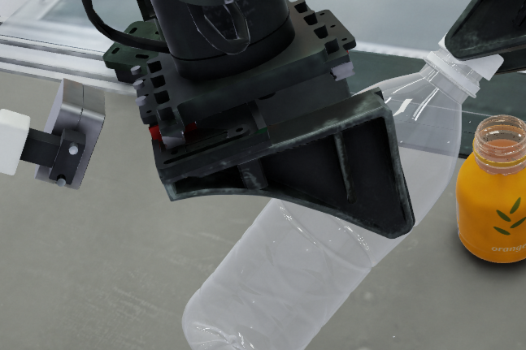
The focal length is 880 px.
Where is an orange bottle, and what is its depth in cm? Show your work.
Location: (519, 183)
Edges: (502, 114), (502, 263)
Size in the image = 263 − 114 = 149 px
Physical size ≈ 11.2 cm
Distance = focal length × physical size / size in the image = 880 × 11.2 / 149 = 66.1 cm
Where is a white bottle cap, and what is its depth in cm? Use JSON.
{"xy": [489, 66], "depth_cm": 41.5}
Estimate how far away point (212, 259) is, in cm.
71.8
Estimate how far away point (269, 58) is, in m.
0.383
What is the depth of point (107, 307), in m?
0.704
